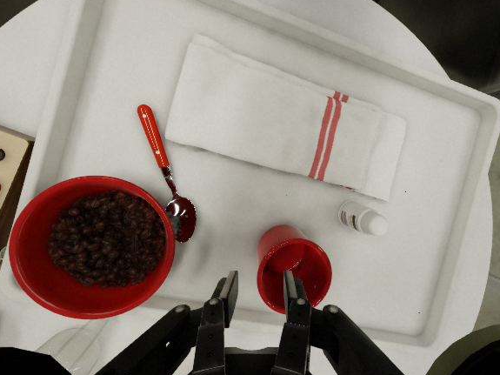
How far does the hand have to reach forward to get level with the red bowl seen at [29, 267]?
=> 4.6cm
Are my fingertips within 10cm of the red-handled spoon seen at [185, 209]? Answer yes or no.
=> no
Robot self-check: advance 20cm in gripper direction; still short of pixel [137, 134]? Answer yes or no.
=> no
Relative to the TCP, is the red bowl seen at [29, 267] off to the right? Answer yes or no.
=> no
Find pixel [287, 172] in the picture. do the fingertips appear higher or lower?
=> lower
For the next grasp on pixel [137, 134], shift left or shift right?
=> left
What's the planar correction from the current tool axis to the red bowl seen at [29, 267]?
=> left by 25.6cm, down by 1.2cm
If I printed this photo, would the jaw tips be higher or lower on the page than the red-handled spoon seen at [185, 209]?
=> lower
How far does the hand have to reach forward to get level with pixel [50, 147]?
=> 7.6cm
